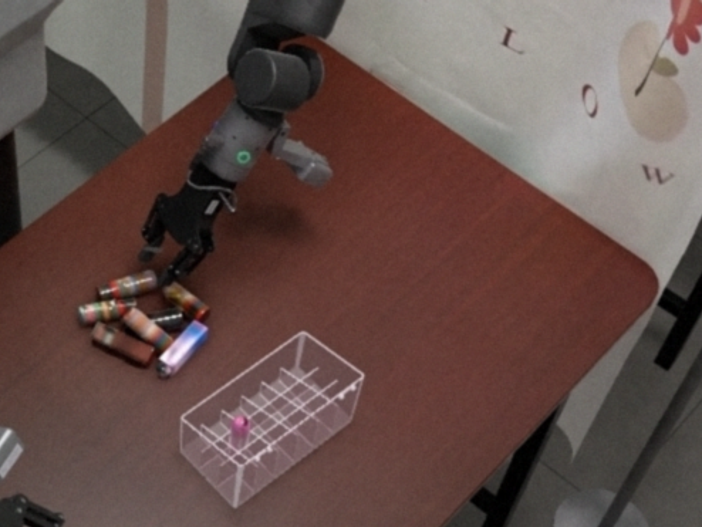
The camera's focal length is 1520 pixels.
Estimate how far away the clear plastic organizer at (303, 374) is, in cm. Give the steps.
Actual size ~ 19.5 cm
Opposite edges: (198, 470), (343, 360)
Apparent size = sqrt((343 - 198)**2 + (470 - 360)**2) = 182 px
Depth = focal length * actual size / apparent size = 1520 * 19.5 / 182 = 162.9 cm
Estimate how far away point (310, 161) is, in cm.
168.6
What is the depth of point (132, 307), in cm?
168.7
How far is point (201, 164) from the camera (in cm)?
163.4
